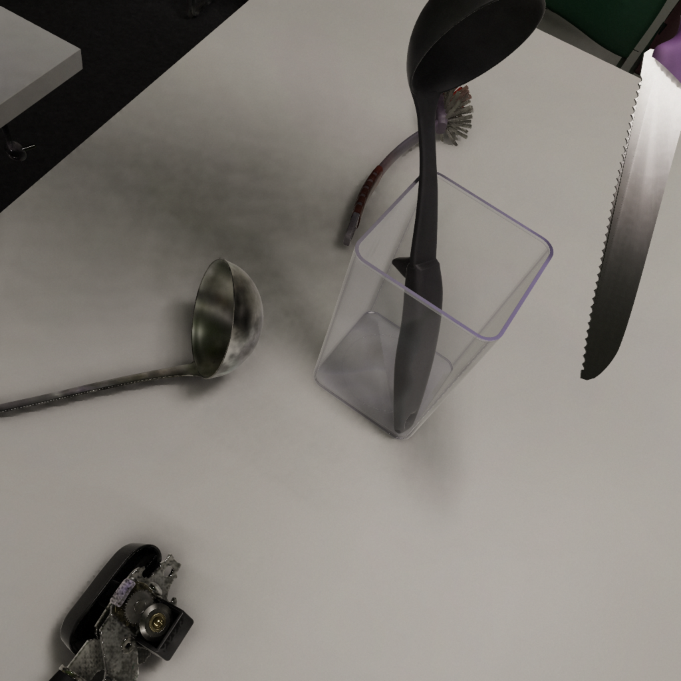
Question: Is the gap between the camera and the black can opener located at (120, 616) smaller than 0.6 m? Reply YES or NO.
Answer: YES

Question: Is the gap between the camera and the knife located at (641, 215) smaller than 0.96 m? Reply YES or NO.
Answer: YES

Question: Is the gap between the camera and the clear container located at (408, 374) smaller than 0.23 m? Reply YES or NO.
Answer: NO

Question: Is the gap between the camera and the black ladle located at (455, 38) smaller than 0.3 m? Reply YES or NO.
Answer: NO

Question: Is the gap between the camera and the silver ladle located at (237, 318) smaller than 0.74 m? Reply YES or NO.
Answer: YES

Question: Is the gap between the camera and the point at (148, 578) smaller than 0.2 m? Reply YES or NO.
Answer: NO

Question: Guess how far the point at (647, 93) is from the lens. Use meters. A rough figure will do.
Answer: 0.40

